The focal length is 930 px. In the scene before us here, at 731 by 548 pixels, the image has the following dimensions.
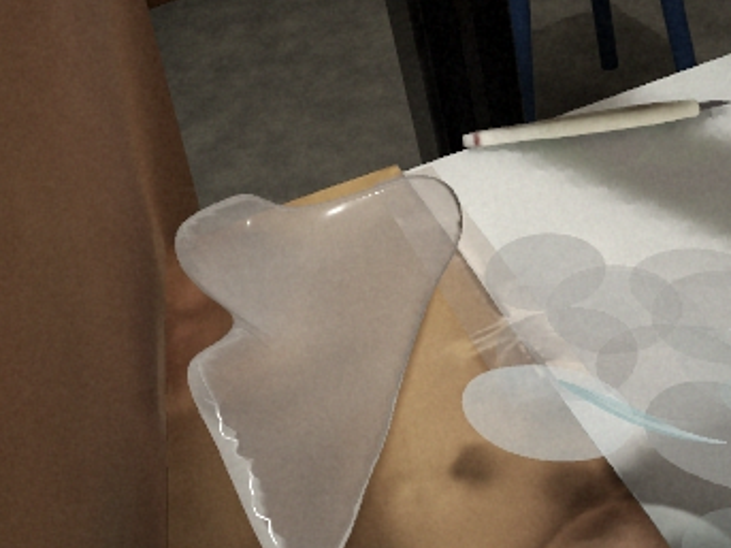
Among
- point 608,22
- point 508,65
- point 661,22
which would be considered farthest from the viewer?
point 661,22

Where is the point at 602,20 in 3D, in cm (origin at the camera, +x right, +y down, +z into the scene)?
(48.1, -52.1, 193.4)

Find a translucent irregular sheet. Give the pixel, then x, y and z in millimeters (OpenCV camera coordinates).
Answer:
[301, 295], at (-33, 11, 480)

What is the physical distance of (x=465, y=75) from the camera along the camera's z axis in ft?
3.168

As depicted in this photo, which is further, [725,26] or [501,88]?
[725,26]

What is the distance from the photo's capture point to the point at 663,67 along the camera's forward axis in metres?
1.993

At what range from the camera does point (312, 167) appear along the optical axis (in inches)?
79.03

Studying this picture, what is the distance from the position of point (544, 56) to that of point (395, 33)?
3.996ft

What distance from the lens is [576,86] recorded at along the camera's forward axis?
6.605 feet

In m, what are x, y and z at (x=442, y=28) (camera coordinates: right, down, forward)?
(0.075, -0.241, 0.911)

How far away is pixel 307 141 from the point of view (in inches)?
82.34

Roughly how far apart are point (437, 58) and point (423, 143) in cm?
16.3

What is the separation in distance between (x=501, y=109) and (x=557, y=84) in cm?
109.3

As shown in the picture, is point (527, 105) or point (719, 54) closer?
point (527, 105)

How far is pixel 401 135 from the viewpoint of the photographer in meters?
2.023

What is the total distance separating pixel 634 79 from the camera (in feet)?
6.502

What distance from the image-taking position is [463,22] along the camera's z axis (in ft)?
2.999

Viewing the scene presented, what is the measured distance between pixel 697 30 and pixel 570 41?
267 mm
